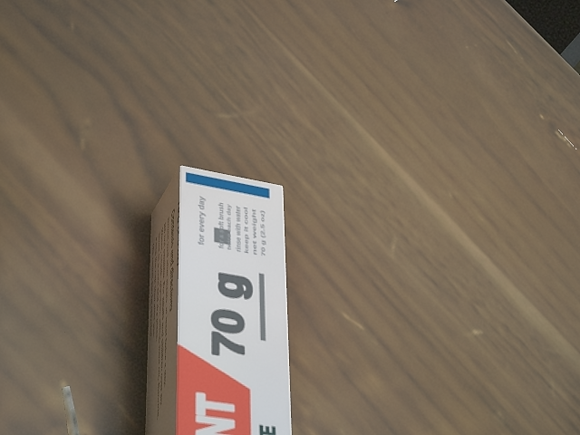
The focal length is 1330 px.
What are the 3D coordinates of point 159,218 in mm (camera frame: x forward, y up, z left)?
(414, 0, 40)

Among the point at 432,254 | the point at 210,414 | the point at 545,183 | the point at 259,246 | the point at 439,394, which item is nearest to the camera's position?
the point at 210,414

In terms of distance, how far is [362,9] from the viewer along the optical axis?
513 millimetres

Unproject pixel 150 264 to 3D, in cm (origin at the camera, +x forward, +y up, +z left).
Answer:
(41.4, -1.4, 4.3)

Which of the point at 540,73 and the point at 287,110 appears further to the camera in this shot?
the point at 540,73

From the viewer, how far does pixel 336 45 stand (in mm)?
498

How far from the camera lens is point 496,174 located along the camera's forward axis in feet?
1.625

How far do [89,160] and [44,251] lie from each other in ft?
0.125

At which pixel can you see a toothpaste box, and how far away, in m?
[239, 275], 0.391 m

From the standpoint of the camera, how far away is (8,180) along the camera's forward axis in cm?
41.2

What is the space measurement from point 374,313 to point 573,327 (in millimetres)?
78

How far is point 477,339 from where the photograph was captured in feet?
1.481

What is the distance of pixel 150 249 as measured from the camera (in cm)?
41.7

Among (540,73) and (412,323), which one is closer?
(412,323)

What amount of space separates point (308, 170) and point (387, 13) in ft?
0.296

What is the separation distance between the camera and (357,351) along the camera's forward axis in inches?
16.93

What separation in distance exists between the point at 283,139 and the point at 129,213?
0.069 meters

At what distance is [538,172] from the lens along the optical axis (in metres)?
0.504
